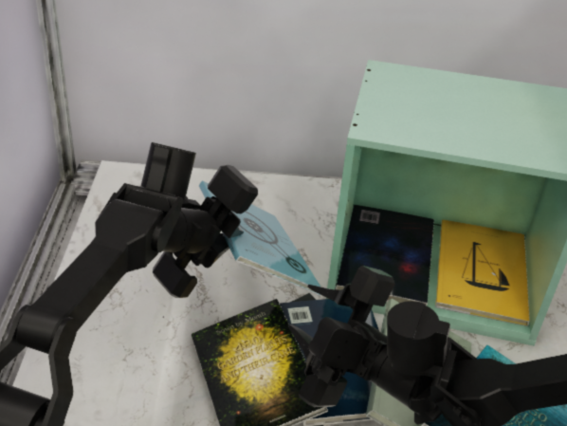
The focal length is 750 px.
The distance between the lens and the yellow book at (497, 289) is 4.3 ft.
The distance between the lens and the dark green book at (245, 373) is 3.8 ft.
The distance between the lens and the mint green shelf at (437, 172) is 4.5 ft.
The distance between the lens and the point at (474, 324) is 4.1 ft.
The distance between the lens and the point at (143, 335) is 4.0 ft.
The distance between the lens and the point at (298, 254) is 3.8 ft.
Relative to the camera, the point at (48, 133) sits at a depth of 4.9 ft.
